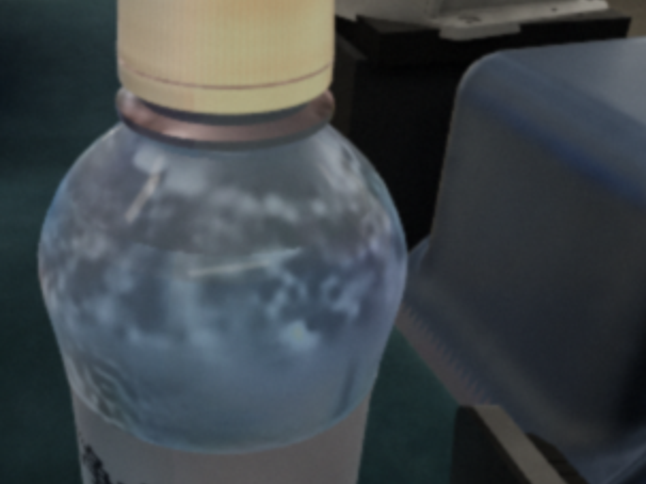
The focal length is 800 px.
Query: Can you tell how far point <75, 99> is from the camera?
A) 49.7 cm
B) 27.8 cm
Result: A) 49.7 cm
Query: Can you tell how far point <265, 320> is from the camera?
A) 2.5 cm
B) 6.6 cm
C) 10.6 cm
D) 4.1 cm
Result: C) 10.6 cm
Query: Can you tell how far point <37, 399> is from the camera?
A) 12.5 cm
B) 26.4 cm
Result: B) 26.4 cm
Query: Can you tell how far point <111, 256> is from the camera?
A) 22.1 cm
B) 10.7 cm
Result: B) 10.7 cm
Query: Can you tell how far point <598, 122> is from the camera?
A) 30.6 cm
B) 44.7 cm
Result: B) 44.7 cm
Query: Can you tell how far point <30, 122> is from the camera?
A) 182.2 cm
B) 91.7 cm
C) 46.2 cm
Result: C) 46.2 cm
